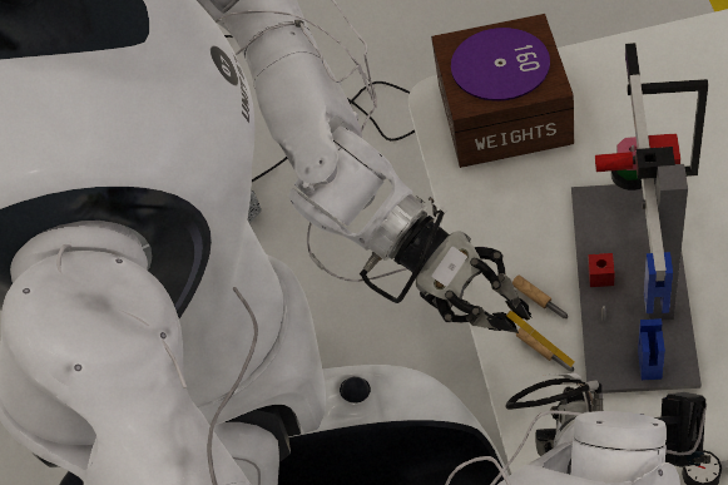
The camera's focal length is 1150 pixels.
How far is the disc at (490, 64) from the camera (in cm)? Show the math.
Actual span ≈ 14.0 cm
Edges: (451, 64), (550, 64)
Apparent span = 550 − 451 = 99 px
Distance from the camera = focal length × actual span / apparent span = 1150 × 14.0 / 99 = 162.6 cm
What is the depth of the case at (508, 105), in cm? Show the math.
Actual span ≈ 19.7 cm
Edges: (492, 23), (519, 155)
Apparent span = √((519 − 492)² + (155 − 23)²) = 135 px
Distance from the camera = focal length × actual span / apparent span = 1150 × 19.7 / 135 = 167.8 cm
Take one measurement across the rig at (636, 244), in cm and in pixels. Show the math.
Actual span ≈ 37.7 cm
Edges: (634, 392), (640, 84)
Apparent span = √((640 − 634)² + (392 − 84)²) = 308 px
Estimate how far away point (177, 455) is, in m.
0.75
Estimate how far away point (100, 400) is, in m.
0.75
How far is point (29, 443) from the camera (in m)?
0.80
